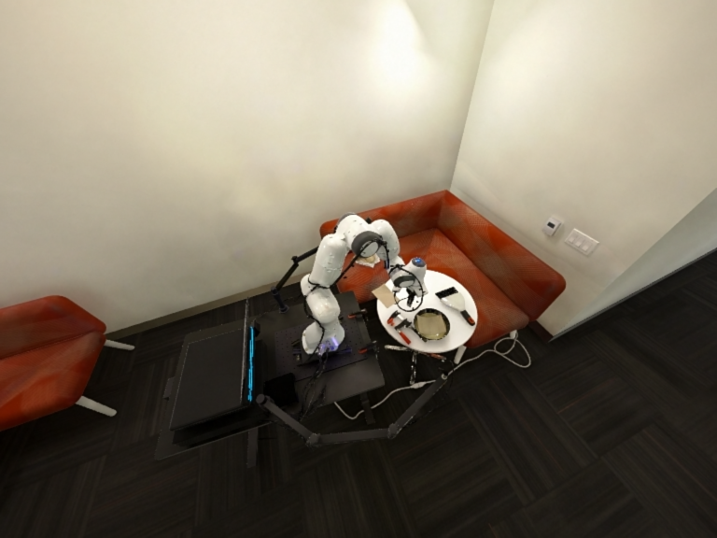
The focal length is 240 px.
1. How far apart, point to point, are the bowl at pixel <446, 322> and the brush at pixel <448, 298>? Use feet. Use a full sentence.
The vector from the bowl at pixel <446, 322> to the brush at pixel <448, 298> has a length of 0.6 feet.
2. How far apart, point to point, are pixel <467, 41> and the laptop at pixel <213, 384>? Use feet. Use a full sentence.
The vector from pixel <467, 41> to the laptop at pixel <213, 384> has a length of 8.6 feet.
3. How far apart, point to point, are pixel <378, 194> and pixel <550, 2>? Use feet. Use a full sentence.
The vector from pixel <378, 194> to pixel <550, 2> has a length of 5.0 feet.
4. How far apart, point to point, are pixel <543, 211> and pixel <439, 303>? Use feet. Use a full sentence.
The vector from pixel <543, 211> to pixel <439, 303> has a length of 3.5 feet.
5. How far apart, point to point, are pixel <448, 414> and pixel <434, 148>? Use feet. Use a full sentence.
The vector from pixel <448, 414> to pixel <434, 148> has a length of 7.2 feet.
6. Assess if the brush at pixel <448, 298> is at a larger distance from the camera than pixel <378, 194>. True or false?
false
